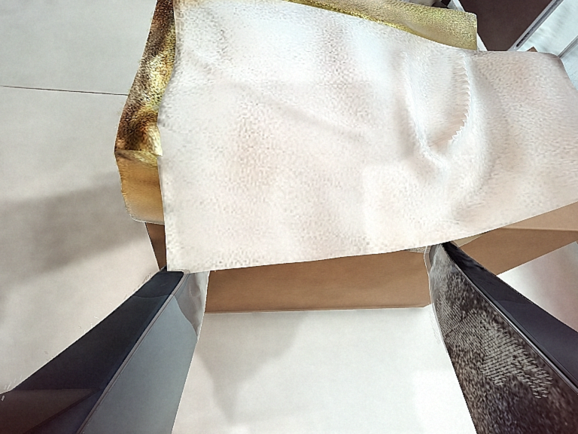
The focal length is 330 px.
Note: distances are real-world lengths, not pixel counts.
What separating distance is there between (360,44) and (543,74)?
0.058 metres

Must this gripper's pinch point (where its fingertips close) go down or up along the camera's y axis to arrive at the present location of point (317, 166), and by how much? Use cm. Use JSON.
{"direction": "up", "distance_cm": 2.5}

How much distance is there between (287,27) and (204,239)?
69mm

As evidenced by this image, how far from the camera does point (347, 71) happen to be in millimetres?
97

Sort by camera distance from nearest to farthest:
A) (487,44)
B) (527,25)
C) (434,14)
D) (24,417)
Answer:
(24,417), (434,14), (527,25), (487,44)

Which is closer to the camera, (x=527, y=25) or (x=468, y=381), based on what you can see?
(x=468, y=381)

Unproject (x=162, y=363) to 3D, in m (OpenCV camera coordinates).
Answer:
(-0.030, 0.034, 0.078)

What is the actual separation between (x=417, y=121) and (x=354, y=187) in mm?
27

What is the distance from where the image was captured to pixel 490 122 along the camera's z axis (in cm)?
10.4

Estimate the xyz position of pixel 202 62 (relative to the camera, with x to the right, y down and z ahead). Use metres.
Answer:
(-0.025, -0.045, 0.096)

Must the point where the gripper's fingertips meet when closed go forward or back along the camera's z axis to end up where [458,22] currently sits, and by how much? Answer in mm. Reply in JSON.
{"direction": "forward", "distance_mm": 31}

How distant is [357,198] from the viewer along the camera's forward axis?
0.095m

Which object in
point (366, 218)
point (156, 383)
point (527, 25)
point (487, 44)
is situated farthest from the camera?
point (487, 44)

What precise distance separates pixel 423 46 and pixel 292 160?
66mm

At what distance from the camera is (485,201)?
0.320ft

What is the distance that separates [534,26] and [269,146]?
58.3 centimetres

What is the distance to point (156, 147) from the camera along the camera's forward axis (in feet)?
0.288

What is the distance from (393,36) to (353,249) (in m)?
0.073

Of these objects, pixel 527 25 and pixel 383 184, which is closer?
pixel 383 184

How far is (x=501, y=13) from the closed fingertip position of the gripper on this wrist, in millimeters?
614

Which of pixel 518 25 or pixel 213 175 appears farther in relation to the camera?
pixel 518 25

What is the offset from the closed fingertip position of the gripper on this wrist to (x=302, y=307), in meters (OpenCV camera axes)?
(0.003, 0.068, 0.178)

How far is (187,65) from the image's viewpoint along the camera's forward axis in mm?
97

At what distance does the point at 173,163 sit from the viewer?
0.291 ft

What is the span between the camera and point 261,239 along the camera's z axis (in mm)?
92

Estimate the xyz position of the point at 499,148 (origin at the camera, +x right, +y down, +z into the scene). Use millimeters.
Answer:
(64, -21, 101)

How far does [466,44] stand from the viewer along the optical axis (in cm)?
14.0
